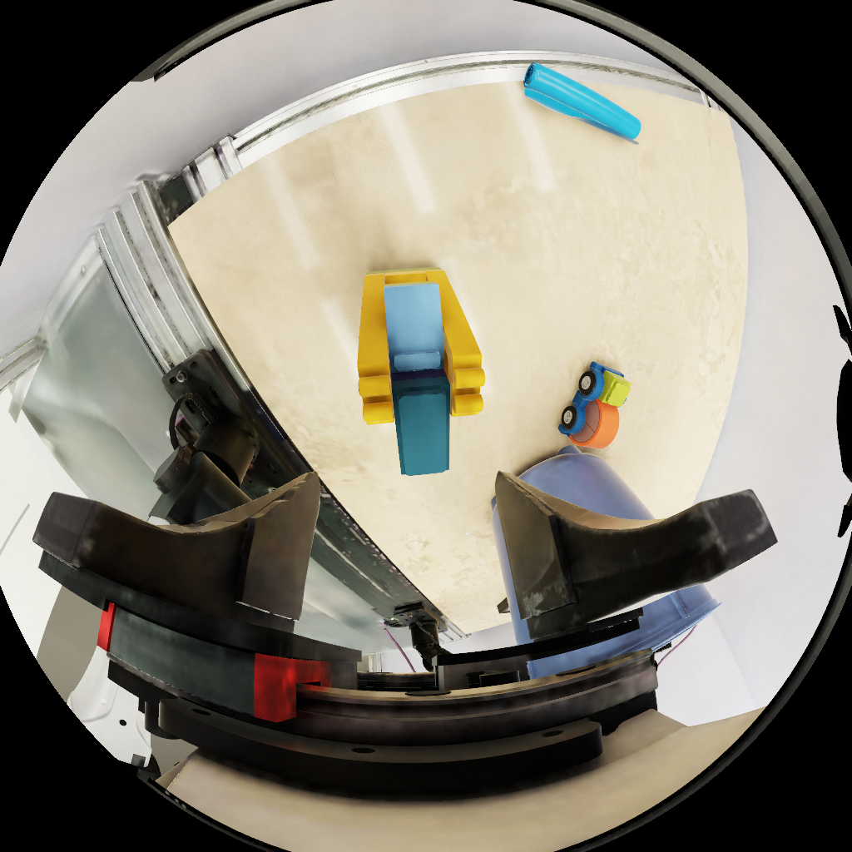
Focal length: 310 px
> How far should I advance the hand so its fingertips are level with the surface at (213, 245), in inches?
7.3 in.
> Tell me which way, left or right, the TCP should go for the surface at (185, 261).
Left.
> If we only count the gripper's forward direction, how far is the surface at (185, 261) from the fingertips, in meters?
0.180 m.
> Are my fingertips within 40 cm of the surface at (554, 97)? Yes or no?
Yes.
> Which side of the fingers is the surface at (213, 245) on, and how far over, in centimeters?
Left: 17.5 cm.
